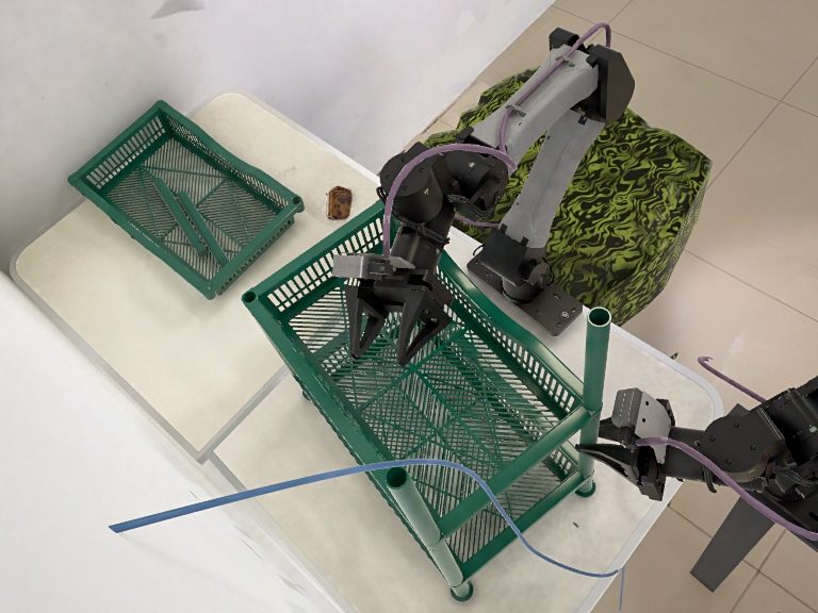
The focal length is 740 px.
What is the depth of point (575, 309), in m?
1.15
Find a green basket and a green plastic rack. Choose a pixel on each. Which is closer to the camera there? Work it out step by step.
Green basket: at (87, 191), depth: about 137.6 cm
Green plastic rack: at (266, 313), depth: about 93.1 cm
Comparison: 93.1 < 137.6
Answer: green plastic rack
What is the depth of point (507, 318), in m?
0.88
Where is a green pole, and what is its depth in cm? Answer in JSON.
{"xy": [593, 354], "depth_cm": 67.8}
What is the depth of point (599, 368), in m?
0.70
